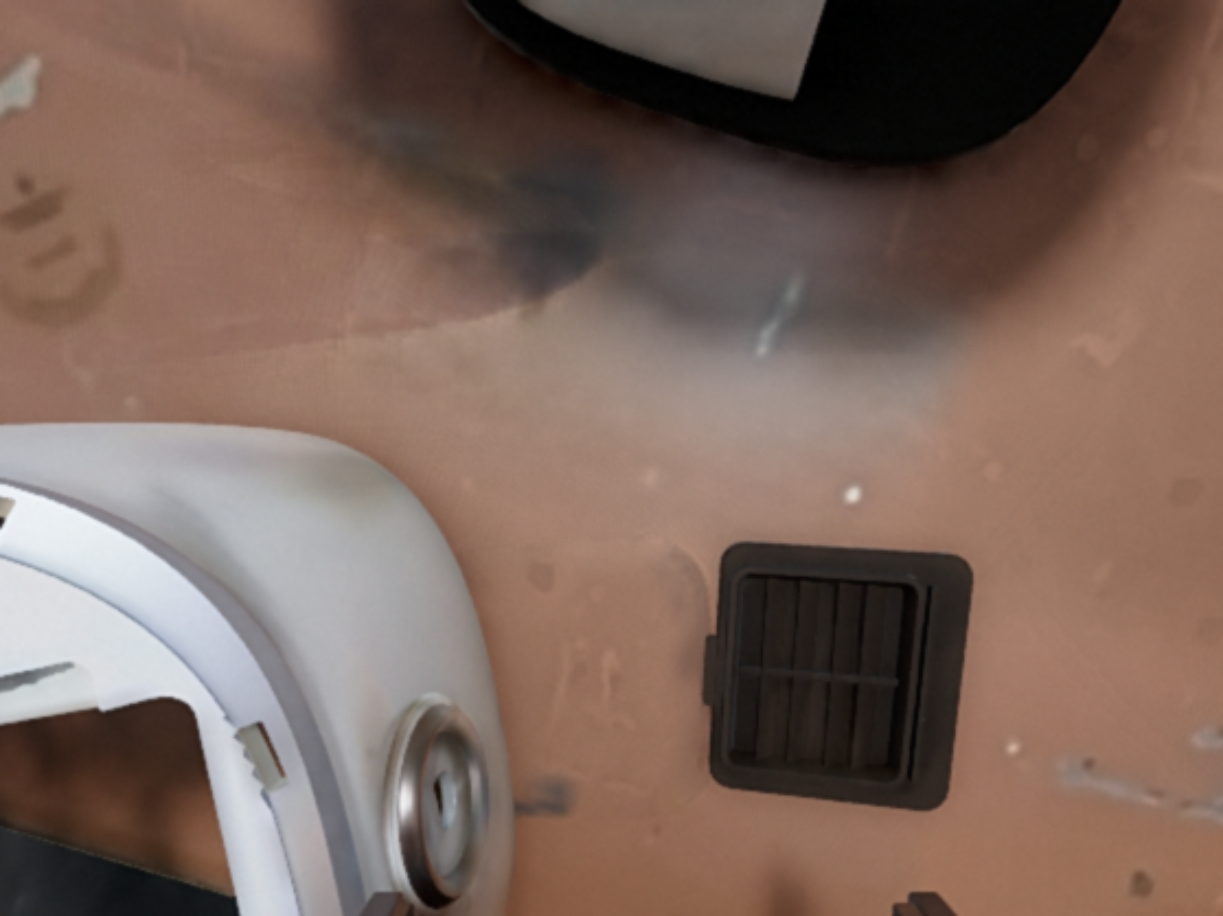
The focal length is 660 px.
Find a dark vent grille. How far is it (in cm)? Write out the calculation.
Position in the image: (814, 719)
Opposite edges: (703, 655), (961, 685)
Apparent span = √((961 - 703)² + (685 - 655)²) = 260 px
Physical span ≈ 7.6 cm
Depth = focal length · physical span / apparent span = 660 · 7.6 / 260 = 19.3 cm
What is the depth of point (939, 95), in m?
0.17
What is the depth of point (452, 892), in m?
0.15
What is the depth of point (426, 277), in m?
0.21
